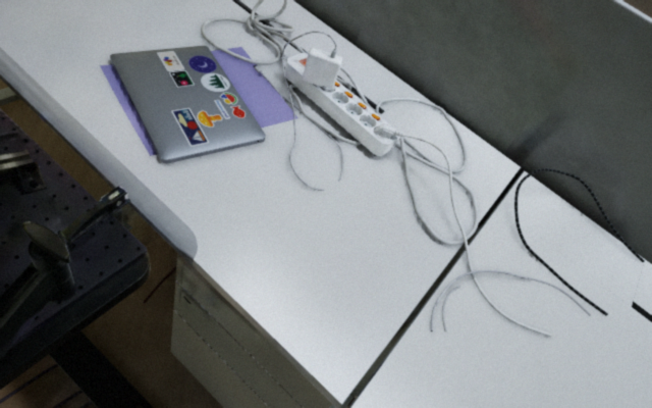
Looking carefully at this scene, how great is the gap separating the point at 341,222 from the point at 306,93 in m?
0.348

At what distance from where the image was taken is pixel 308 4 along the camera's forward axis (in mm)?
1268

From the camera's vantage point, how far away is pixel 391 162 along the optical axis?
3.250ft

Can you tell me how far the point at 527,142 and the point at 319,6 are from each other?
665mm

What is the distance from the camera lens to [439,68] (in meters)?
1.121

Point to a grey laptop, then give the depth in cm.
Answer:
(198, 106), 89.9 cm

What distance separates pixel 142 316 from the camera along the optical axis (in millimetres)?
1345

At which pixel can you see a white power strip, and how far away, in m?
[349, 114], 0.970 m

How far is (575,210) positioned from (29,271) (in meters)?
1.098

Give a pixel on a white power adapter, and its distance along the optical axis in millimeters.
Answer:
(323, 63), 949 millimeters

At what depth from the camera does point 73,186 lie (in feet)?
2.264

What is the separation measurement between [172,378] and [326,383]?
78.4 centimetres

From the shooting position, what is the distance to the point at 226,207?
2.600ft

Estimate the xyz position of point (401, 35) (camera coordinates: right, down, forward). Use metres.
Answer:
(0.193, -0.428, 1.138)

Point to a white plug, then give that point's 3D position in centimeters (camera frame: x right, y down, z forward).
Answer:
(383,132), at (12.2, -15.2, 95.1)

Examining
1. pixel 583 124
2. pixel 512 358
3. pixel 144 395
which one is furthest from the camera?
pixel 144 395

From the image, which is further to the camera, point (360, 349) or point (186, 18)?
point (186, 18)

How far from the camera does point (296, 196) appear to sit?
0.854 metres

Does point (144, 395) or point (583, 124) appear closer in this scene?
point (583, 124)

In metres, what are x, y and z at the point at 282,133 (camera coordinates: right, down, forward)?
(-0.092, -0.150, 0.948)

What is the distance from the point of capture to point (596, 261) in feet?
3.243

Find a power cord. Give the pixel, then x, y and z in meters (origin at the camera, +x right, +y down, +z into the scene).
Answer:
(425,223), at (0.198, 0.040, 0.891)
